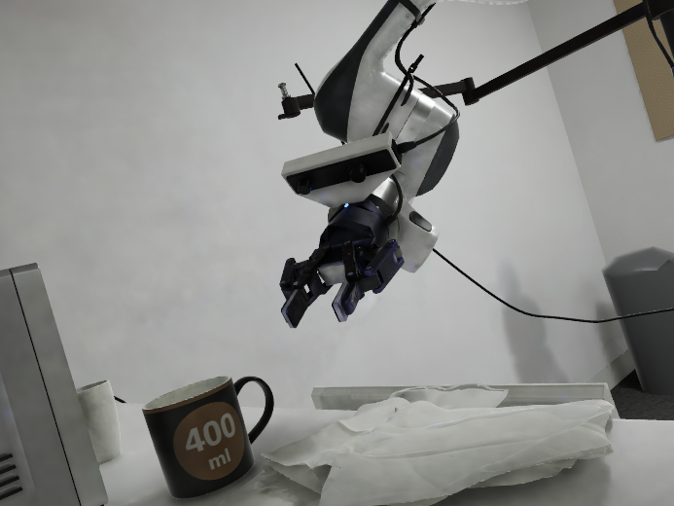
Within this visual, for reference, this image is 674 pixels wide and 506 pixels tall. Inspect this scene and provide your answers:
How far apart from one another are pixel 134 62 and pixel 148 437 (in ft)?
3.95

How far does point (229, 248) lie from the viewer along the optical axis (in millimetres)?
1768

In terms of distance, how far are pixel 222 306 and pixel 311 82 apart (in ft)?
2.94

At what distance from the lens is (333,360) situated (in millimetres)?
1928

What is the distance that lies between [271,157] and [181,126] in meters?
0.32

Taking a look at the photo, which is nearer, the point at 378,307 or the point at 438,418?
the point at 438,418

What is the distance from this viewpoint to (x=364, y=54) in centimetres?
66.8

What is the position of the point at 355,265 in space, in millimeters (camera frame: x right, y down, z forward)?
(18, 12, 577)

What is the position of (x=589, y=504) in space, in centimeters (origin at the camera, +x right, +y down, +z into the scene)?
(14.5, 14.4, 33.2)

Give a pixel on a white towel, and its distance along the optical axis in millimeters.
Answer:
[418,415], 530 millimeters

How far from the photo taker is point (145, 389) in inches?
60.56

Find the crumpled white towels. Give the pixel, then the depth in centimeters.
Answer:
(495, 449), 40.4 centimeters

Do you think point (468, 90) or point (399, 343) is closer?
point (468, 90)

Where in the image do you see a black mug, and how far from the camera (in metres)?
(197, 465), 0.543 metres

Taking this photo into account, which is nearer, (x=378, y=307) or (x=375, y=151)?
(x=375, y=151)

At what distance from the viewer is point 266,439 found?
0.67 meters

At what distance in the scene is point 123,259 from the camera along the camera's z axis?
1566mm

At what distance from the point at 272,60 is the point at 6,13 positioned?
31.77 inches

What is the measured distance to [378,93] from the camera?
66.7 cm

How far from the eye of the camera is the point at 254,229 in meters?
1.84
